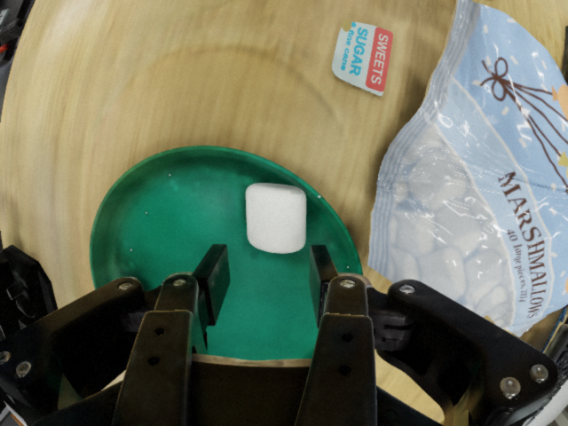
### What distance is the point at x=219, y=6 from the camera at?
Roughly 11.8 cm.

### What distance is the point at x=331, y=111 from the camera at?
Roughly 13.3 cm.

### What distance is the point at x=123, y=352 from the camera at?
Roughly 6.4 cm.

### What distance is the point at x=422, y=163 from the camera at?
Roughly 10.9 cm.

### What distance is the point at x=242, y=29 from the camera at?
Roughly 12.2 cm.

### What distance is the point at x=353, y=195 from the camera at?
Roughly 14.3 cm.

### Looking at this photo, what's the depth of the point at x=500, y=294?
It's 10.0 cm away.

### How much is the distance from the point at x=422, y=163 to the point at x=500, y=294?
It comes to 8.9 cm.

